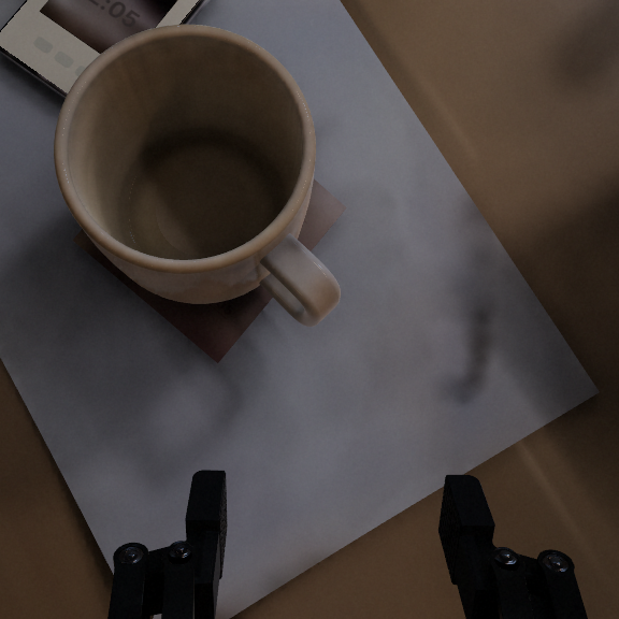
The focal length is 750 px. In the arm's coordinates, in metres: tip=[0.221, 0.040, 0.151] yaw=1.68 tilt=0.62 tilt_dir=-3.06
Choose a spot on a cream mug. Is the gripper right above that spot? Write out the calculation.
Cream mug: pixel (230, 145)
Where the gripper would land: (307, 479)
Gap right in the picture ≈ -0.034 m
Gap up in the picture ≈ 0.140 m
Picture right, in the arm's axes = (cos(yaw), sin(yaw)) = (cos(1.68), sin(1.68)) = (-0.109, 0.994)
Picture up, in the arm's axes = (-sin(yaw), cos(yaw)) = (-0.994, -0.109)
Move = gap right × picture right + gap up × picture up = -0.034 × (-0.109, 0.994) + 0.140 × (-0.994, -0.109) = (-0.135, -0.049) m
Goal = tip + move = (0.221, 0.040) + (-0.135, -0.049) = (0.086, -0.009) m
Distance to move = √((-0.135)² + (-0.049)²) = 0.144 m
Lined up (within 0.02 m)? 0.144 ≥ 0.02, so no
